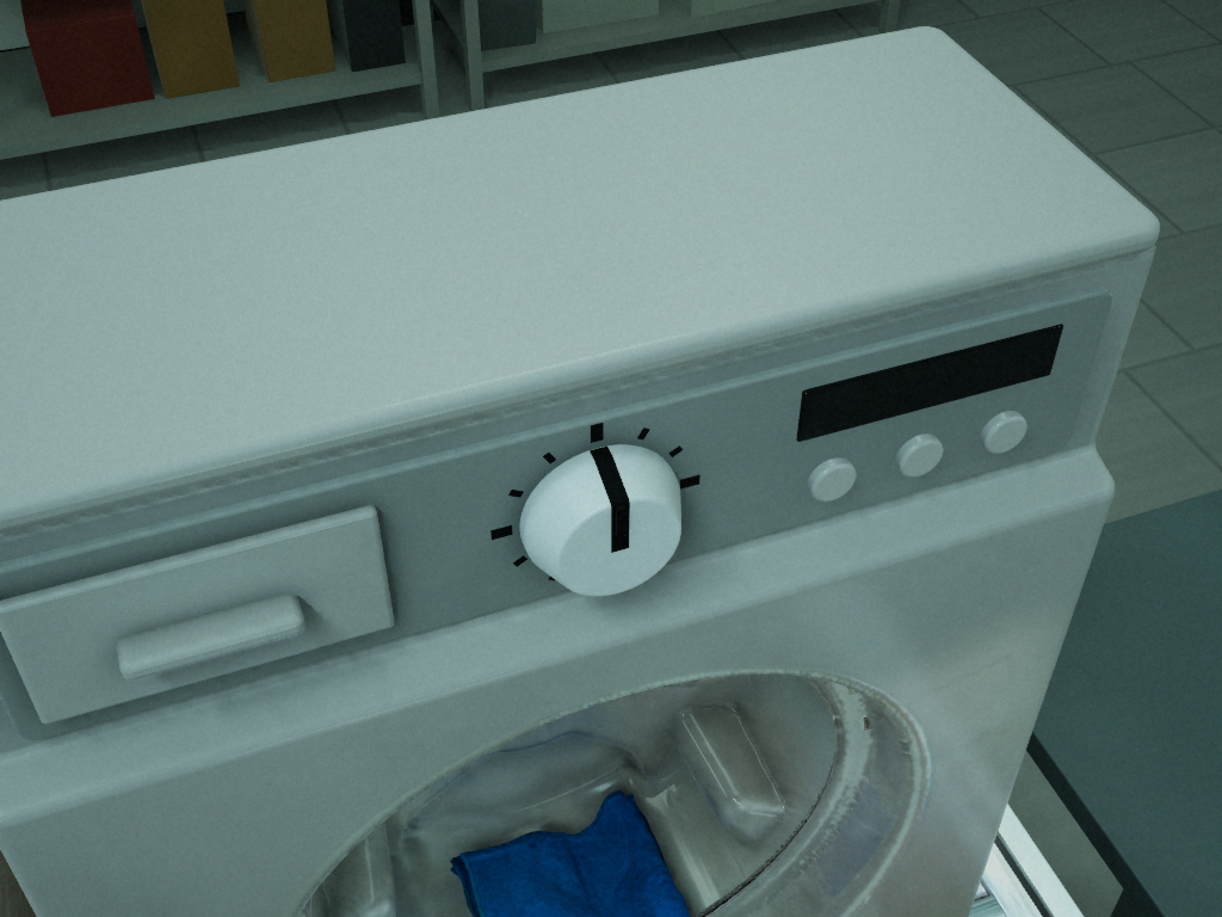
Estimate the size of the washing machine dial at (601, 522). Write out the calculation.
True size ≈ 4.8 cm
Opposite edges: (530, 558), (678, 484)
Size in pixels = √((678 − 530)² + (558 − 484)²) = 165 px
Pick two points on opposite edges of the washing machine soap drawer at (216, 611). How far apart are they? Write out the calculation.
True size ≈ 10.0 cm
Opposite edges: (15, 664), (385, 568)
Size in pixels = √((385 − 15)² + (664 − 568)²) = 382 px
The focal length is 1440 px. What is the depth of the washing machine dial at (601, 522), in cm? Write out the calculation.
Depth = focal length × true size ÷ size in pixels = 1440 × 4.8 ÷ 165 = 41.9 cm
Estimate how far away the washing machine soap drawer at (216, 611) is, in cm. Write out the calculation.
Depth = focal length × true size ÷ size in pixels = 1440 × 10.0 ÷ 382 = 37.7 cm
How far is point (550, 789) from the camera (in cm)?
71.6
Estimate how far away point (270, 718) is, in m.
0.42
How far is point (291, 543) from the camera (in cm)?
38.7
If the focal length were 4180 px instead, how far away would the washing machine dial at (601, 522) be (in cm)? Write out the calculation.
Depth = focal length × true size ÷ size in pixels = 4180 × 4.8 ÷ 165 = 121.6 cm
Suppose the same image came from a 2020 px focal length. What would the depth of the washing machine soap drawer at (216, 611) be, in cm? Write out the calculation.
Depth = focal length × true size ÷ size in pixels = 2020 × 10.0 ÷ 382 = 52.9 cm
